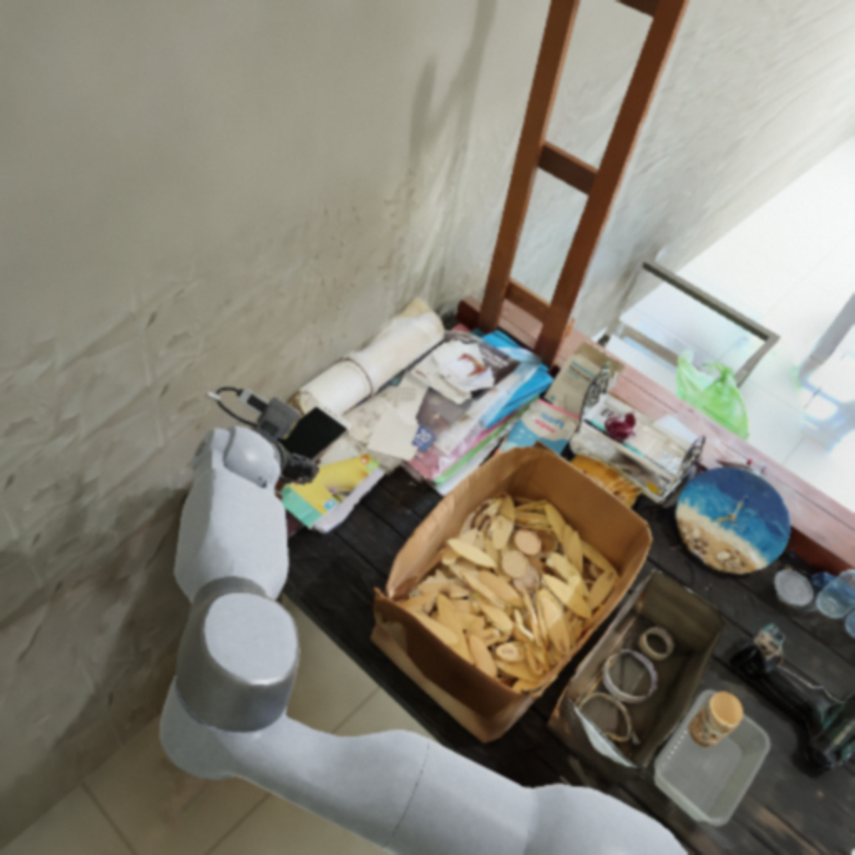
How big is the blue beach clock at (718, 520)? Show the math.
Actual size ≈ 20.2 cm
Edges: (676, 520), (789, 520)
Size in pixels = 789 − 676 = 113 px
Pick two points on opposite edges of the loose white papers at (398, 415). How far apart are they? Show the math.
Actual size ≈ 7.6 cm
Edges: (385, 409), (419, 425)
Size in pixels = √((419 − 385)² + (425 − 409)²) = 38 px
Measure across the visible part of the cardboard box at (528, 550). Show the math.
Actual size ≈ 43.0 cm
Edges: (418, 684), (590, 477)
Size in pixels = √((590 − 418)² + (684 − 477)²) = 269 px
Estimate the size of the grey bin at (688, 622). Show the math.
Actual size ≈ 31.6 cm
Edges: (583, 761), (697, 594)
Size in pixels = √((697 − 583)² + (761 − 594)²) = 202 px
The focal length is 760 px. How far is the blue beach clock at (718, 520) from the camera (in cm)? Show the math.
Distance from the camera = focal length × actual size / size in pixels = 760 × 20.2 / 113 = 135.9 cm
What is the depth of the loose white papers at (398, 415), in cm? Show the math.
Distance from the camera = focal length × actual size / size in pixels = 760 × 7.6 / 38 = 152.0 cm
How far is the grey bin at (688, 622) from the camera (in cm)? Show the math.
Distance from the camera = focal length × actual size / size in pixels = 760 × 31.6 / 202 = 118.9 cm
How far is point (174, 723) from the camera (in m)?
0.580
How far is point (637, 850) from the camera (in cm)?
57.0
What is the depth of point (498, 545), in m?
1.277
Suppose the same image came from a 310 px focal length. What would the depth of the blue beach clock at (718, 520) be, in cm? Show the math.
Distance from the camera = focal length × actual size / size in pixels = 310 × 20.2 / 113 = 55.4 cm
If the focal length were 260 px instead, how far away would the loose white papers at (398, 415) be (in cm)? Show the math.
Distance from the camera = focal length × actual size / size in pixels = 260 × 7.6 / 38 = 52.0 cm
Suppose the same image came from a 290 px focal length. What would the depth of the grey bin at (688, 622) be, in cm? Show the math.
Distance from the camera = focal length × actual size / size in pixels = 290 × 31.6 / 202 = 45.4 cm
